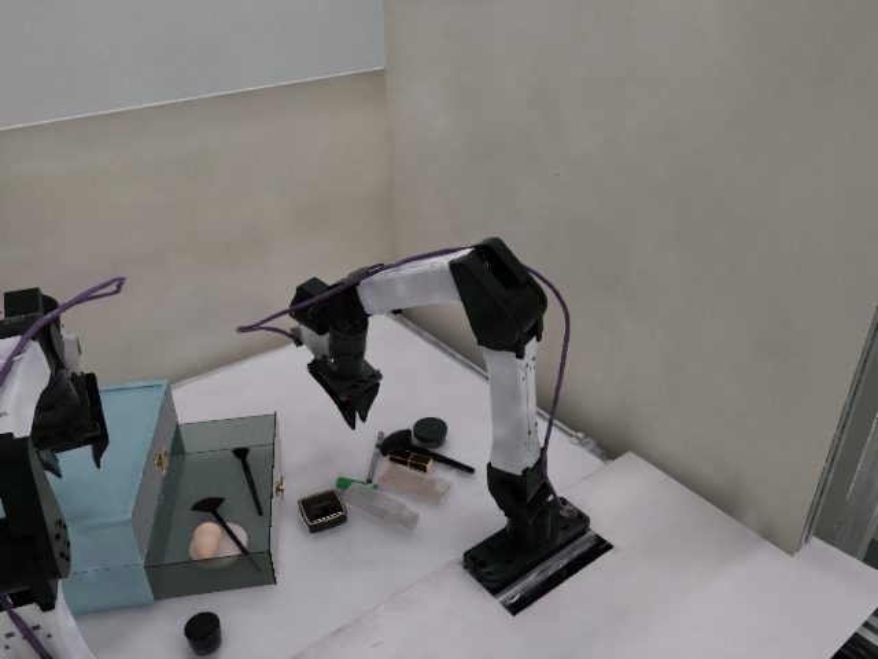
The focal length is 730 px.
**the depth at the clear eyeshadow palette at pixel column 416, row 481? Use inches. Reply in plain English.**
In this image, the depth of the clear eyeshadow palette at pixel column 416, row 481 is roughly 48.2 inches.

**5 inches: is the black square compact at pixel column 334, row 508 wider than that? Answer yes or no.**
No

**Say which is nearer to the lens: the peach makeup sponge at pixel column 210, row 537 or the black makeup brush at pixel column 401, row 435. Reply in plain English.**
Comparing how far the peach makeup sponge at pixel column 210, row 537 and the black makeup brush at pixel column 401, row 435 are from the camera, the nearer is the peach makeup sponge.

